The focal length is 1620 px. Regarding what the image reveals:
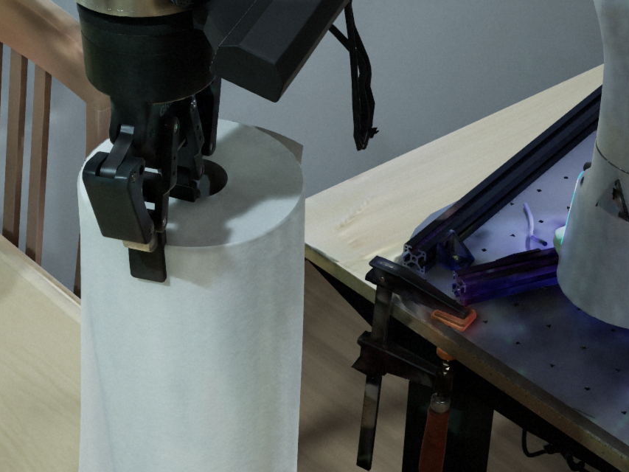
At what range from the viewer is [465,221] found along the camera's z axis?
1549 mm

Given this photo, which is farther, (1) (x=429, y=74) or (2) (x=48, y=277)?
(1) (x=429, y=74)

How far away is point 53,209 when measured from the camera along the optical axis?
2.350m

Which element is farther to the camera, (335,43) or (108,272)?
(335,43)

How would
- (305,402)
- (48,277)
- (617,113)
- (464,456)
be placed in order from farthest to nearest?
1. (305,402)
2. (464,456)
3. (48,277)
4. (617,113)

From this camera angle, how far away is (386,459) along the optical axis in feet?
7.849

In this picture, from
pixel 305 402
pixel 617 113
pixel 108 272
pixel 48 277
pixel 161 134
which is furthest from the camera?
pixel 305 402

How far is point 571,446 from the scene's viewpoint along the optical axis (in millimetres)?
1415

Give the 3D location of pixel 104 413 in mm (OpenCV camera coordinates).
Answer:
(-137, 116, 1057)

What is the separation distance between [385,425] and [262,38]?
1.698 meters

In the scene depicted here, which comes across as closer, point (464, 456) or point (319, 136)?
point (464, 456)

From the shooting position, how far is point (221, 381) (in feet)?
3.278

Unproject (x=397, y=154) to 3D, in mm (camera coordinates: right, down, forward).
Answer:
(146, -144, 2876)

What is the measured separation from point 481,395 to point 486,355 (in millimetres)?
76

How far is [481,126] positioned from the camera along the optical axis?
177.0 cm

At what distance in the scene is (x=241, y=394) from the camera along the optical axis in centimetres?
101.1

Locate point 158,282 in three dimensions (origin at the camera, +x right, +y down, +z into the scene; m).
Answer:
(-0.092, 0.028, 0.953)

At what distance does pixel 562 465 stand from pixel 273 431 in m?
1.415

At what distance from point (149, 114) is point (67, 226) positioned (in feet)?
5.036

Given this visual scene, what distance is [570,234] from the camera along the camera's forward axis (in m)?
1.435

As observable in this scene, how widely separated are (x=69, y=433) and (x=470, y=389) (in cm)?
40.5

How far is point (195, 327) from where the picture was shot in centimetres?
97.0

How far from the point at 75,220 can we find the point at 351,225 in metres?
0.880
